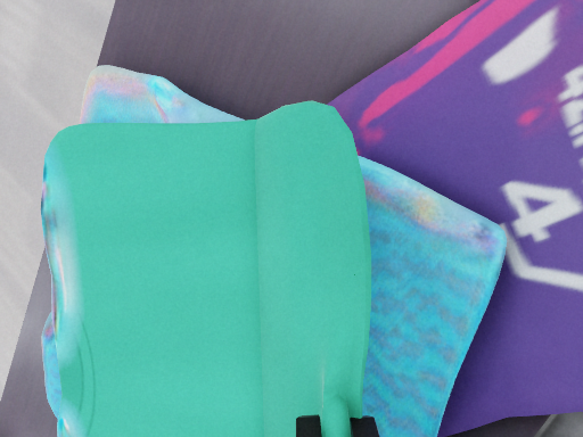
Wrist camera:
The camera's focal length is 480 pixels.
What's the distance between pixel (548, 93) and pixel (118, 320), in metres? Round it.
0.29
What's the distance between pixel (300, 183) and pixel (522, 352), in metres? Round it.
0.12
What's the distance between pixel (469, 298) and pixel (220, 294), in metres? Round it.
0.14
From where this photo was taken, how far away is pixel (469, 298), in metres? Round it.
0.21
